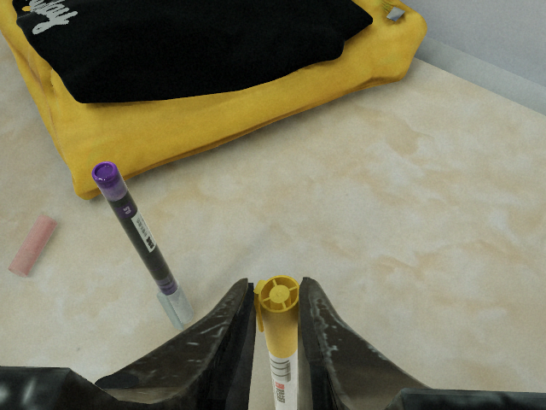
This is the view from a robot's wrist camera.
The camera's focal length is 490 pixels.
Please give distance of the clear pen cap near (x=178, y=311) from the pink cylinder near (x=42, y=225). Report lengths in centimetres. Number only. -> 12.1
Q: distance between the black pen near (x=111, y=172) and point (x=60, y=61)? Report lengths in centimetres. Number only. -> 17.0
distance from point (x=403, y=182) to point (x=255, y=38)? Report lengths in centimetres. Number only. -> 14.4
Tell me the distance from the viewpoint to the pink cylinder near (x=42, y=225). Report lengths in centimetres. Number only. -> 32.8
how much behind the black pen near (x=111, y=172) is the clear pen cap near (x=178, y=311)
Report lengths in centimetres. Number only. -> 9.6
